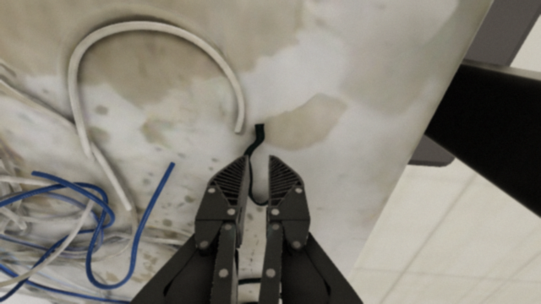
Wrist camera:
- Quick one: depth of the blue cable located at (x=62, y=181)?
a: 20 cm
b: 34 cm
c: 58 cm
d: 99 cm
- a
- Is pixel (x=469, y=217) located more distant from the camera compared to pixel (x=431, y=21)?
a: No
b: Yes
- b
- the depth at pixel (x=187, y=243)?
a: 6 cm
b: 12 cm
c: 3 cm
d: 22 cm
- b
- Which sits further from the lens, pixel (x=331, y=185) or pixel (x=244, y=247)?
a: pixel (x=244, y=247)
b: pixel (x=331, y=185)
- a
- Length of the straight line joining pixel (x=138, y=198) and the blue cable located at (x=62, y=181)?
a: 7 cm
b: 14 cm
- a
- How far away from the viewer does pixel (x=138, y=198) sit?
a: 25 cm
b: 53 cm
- a
